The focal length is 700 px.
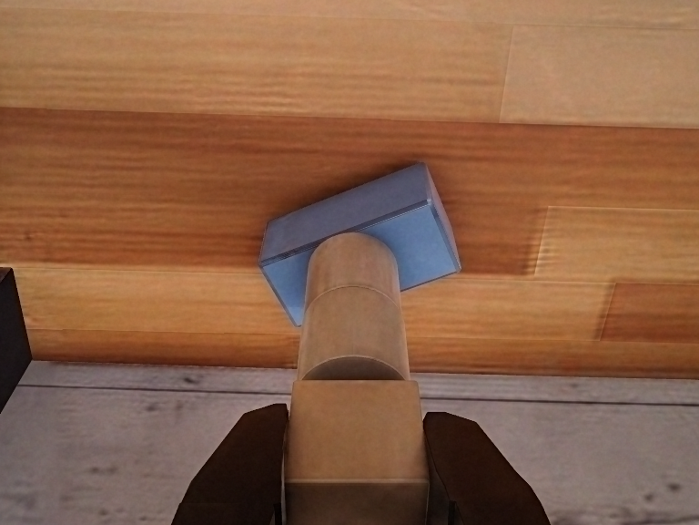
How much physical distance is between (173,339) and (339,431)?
0.483 feet

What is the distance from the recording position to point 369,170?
23.8 centimetres

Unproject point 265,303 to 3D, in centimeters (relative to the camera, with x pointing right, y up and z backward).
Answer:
(-3.2, -1.6, -26.8)

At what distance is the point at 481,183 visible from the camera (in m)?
0.241

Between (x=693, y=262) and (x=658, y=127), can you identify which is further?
(x=693, y=262)

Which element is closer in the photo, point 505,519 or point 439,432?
point 505,519

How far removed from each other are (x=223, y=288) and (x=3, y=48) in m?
0.107

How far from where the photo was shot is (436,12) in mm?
210

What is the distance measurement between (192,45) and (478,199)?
0.107m

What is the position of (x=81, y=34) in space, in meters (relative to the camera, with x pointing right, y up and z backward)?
(-0.081, 0.069, -0.214)

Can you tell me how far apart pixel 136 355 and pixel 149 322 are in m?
0.018

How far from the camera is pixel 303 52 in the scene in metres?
0.217

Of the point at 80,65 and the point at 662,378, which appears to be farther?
the point at 662,378

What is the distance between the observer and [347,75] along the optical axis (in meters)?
0.221

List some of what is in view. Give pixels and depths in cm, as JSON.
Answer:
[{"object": "blue block", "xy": [401, 227], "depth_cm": 21.7}]

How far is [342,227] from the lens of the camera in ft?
0.724

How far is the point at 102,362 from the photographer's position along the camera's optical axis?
0.933 feet

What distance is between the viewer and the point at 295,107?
0.226 meters
